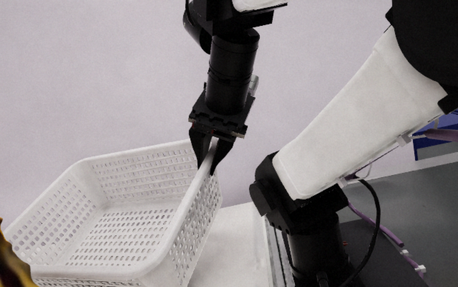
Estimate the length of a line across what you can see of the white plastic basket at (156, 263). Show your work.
True span ≈ 35.1 cm
Edge pixels: (8, 226), (218, 210)
Apparent span = √((218 - 8)² + (226 - 210)²) = 211 px
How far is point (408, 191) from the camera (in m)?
0.540
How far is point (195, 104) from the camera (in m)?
0.439
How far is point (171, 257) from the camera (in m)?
0.379
